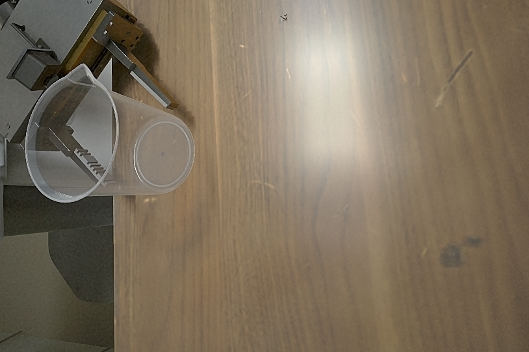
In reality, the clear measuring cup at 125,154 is 73 mm wide.
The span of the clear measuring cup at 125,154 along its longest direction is 108 mm.
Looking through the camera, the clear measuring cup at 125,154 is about 208 mm away.
